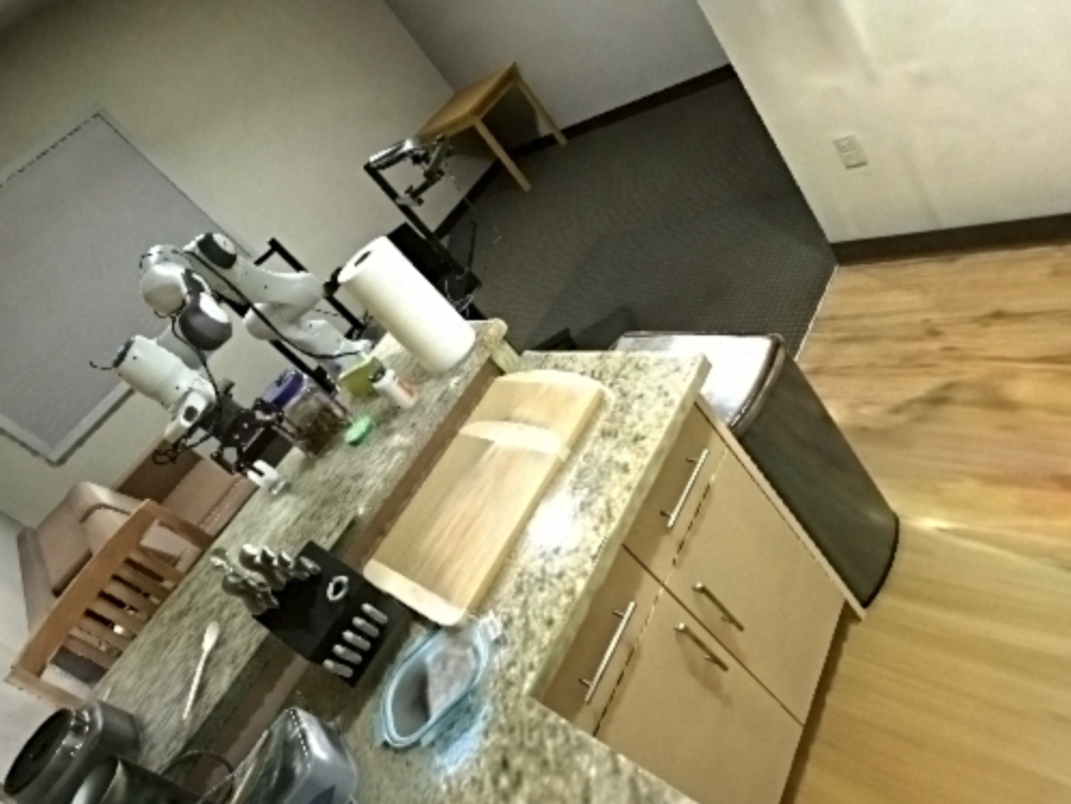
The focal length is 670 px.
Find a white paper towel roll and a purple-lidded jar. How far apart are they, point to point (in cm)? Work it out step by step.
White paper towel roll: at (407, 291), depth ≈ 133.0 cm
Purple-lidded jar: at (323, 420), depth ≈ 145.4 cm
Difference across the image ≈ 34.3 cm
Depth difference = 145.4 − 133.0 = 12.4 cm
Straight-line distance = √(difference across the image² + depth difference²) = √(34.3² + 12.4²) = 36.5 cm
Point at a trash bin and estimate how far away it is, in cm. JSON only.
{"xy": [762, 413], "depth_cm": 127.3}
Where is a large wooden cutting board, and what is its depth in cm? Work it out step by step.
Pixel: (545, 409)
Edge pixels: (408, 607), (558, 372)
Size in pixels = √((558 − 408)² + (607 − 372)²) = 279 px
Actual size ≈ 48.9 cm
Distance from the camera = focal length × actual size / size in pixels = 670 × 48.9 / 279 = 117.4 cm
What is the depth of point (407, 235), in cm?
255.7
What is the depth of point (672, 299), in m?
2.887
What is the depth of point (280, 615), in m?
0.976
